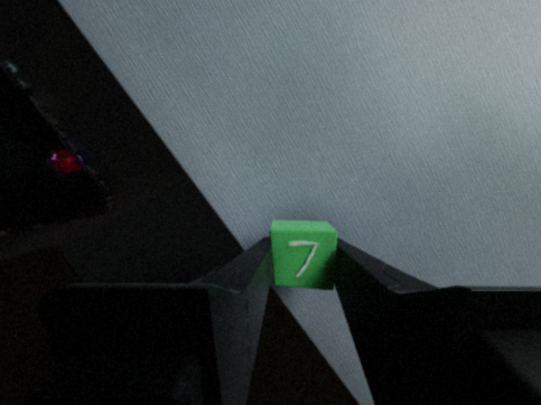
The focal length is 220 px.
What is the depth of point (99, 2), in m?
0.113
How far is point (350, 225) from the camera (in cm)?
13.4
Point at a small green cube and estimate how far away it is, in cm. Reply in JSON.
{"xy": [301, 251], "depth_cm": 9.6}
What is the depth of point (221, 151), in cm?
12.6
